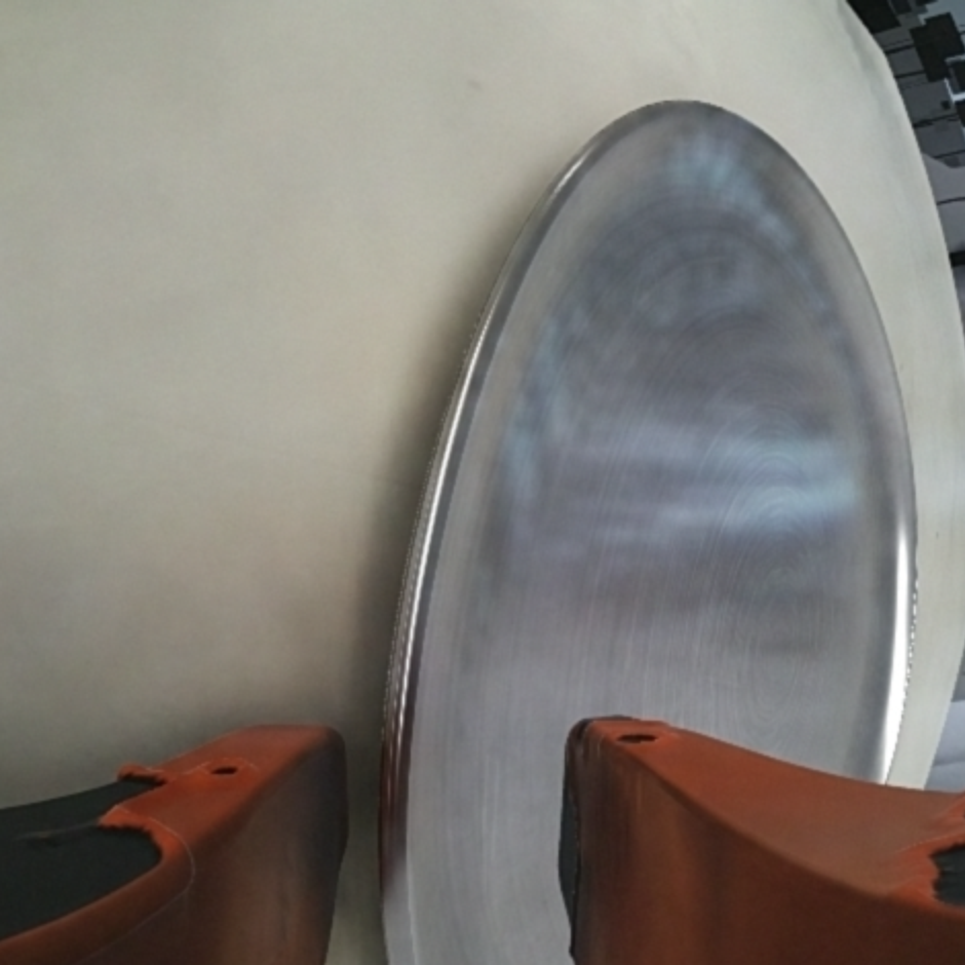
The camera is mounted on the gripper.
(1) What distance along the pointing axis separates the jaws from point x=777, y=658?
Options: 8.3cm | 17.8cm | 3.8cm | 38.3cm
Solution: 8.3cm
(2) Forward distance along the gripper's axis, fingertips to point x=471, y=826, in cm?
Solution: 1.7cm.
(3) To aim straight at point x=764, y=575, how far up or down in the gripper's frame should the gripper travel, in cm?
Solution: 1.9cm up.
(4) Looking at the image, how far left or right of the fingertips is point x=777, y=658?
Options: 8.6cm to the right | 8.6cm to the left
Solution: 8.6cm to the right
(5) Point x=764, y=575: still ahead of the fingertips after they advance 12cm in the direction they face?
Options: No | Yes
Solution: No
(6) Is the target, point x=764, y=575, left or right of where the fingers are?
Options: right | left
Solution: right
